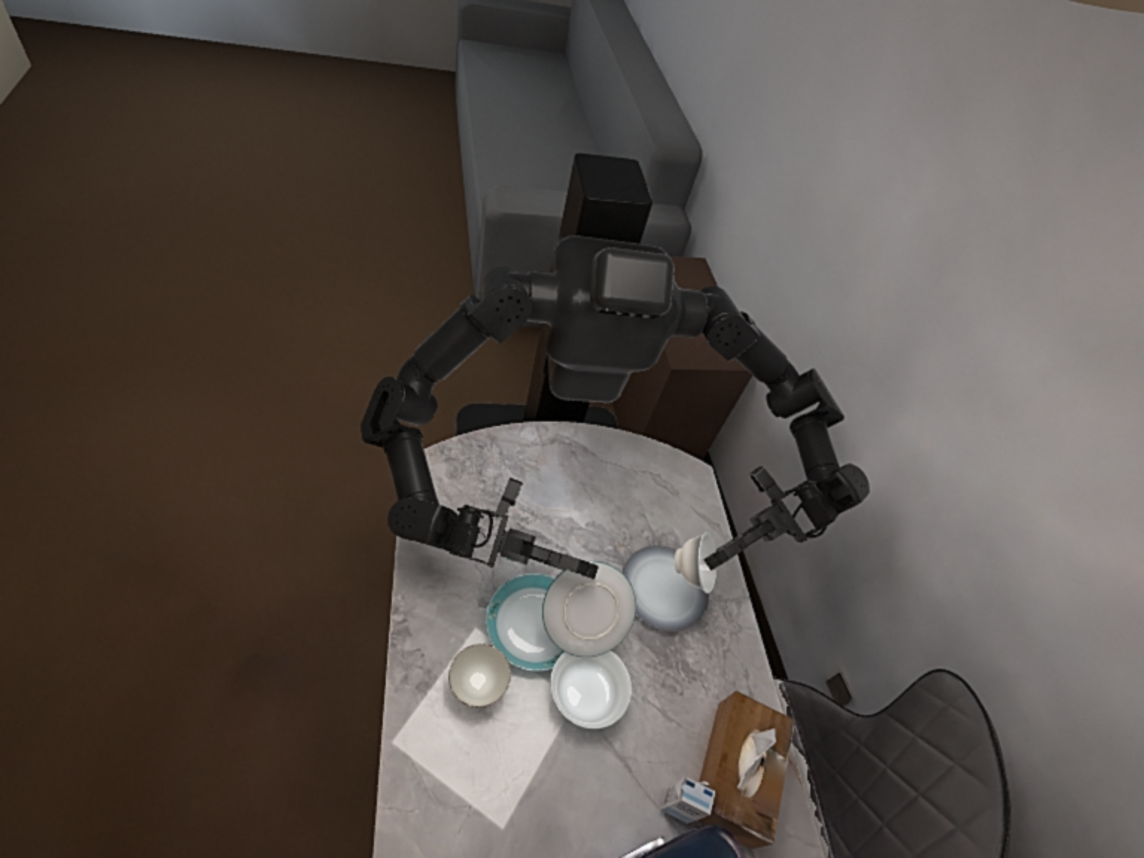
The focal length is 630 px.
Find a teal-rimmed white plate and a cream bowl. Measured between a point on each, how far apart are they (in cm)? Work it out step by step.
Teal-rimmed white plate: at (571, 607), depth ≈ 121.2 cm
Cream bowl: at (487, 679), depth ≈ 121.1 cm
Difference across the image ≈ 21.3 cm
Depth difference = 121.2 - 121.1 = 0.1 cm
Total distance = sqrt(difference across the image^2 + depth difference^2) = sqrt(21.3^2 + 0.1^2) = 21.3 cm
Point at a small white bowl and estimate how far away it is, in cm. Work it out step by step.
Pixel: (696, 568)
Opposite edges: (695, 538), (695, 586)
Apparent size = 586 - 538 = 48 px
Physical size ≈ 9.3 cm
Depth = focal length * physical size / apparent size = 630 * 9.3 / 48 = 122.1 cm
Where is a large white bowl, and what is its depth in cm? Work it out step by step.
Pixel: (589, 684)
Opposite edges: (551, 692), (631, 689)
Apparent size = sqrt((631 - 551)^2 + (692 - 689)^2) = 80 px
Physical size ≈ 15.6 cm
Depth = focal length * physical size / apparent size = 630 * 15.6 / 80 = 122.8 cm
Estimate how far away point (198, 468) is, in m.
2.209
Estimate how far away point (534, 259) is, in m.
2.631
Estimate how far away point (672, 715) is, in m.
1.249
